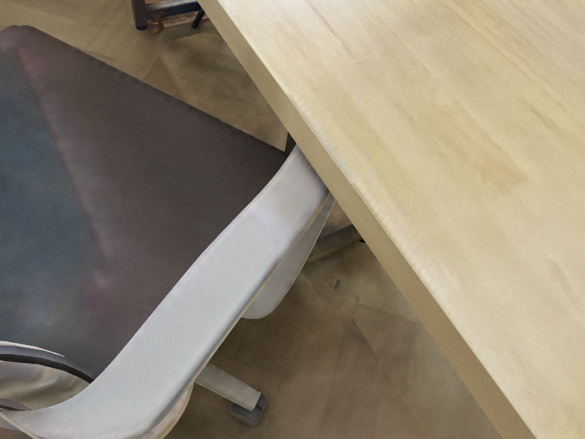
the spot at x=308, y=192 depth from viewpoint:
37.2 centimetres
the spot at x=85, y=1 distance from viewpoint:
142.7 centimetres
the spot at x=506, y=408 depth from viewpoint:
26.9 centimetres
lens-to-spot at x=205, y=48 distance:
138.2 centimetres
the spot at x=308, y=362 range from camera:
95.4 centimetres
